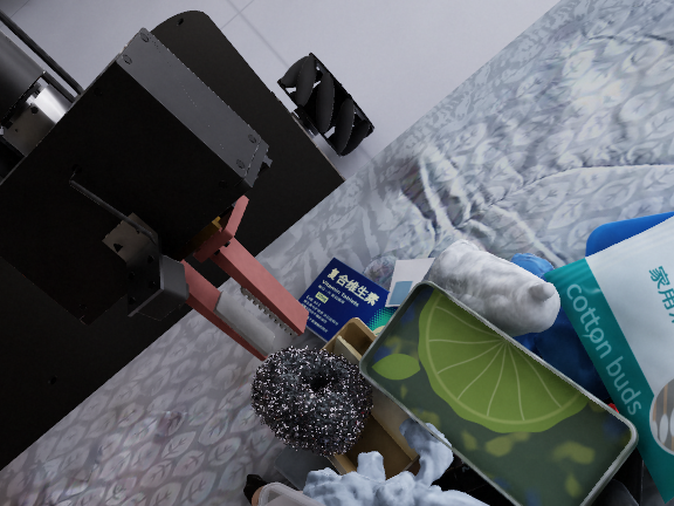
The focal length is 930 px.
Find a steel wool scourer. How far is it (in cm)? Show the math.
Position in the image: (329, 414)
Opposite edges: (254, 381), (366, 418)
Size in pixels = sqrt((366 - 254)**2 + (418 - 381)**2) = 118 px
Real size ~ 7.0 cm
Depth = focal length * real size / size in pixels = 930 * 7.0 / 118 = 55.2 cm
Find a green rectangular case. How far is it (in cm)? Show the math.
Position in the image: (497, 418)
Opposite edges: (383, 328), (604, 486)
Size in pixels = sqrt((604 - 383)**2 + (486 - 328)**2) = 272 px
Real size ~ 15.3 cm
Depth = focal length * real size / size in pixels = 930 * 15.3 / 272 = 52.3 cm
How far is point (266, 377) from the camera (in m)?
0.560
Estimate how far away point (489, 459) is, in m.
0.497
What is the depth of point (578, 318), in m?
0.503
